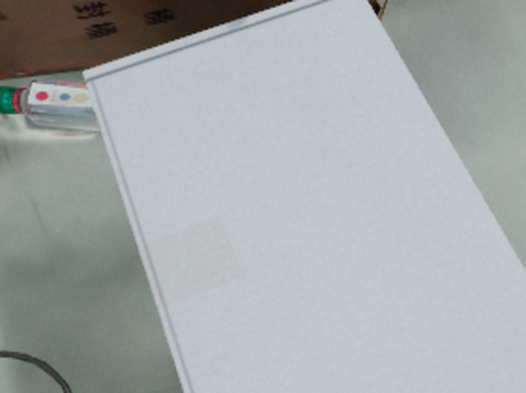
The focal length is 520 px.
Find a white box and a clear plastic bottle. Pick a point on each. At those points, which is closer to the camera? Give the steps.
White box: at (263, 231), depth: about 34.2 cm
Clear plastic bottle: at (73, 103), depth: about 79.9 cm
Depths: 34.2 < 79.9
Answer: white box
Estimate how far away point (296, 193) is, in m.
0.351
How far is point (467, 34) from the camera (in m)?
0.918
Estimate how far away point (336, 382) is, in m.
0.308
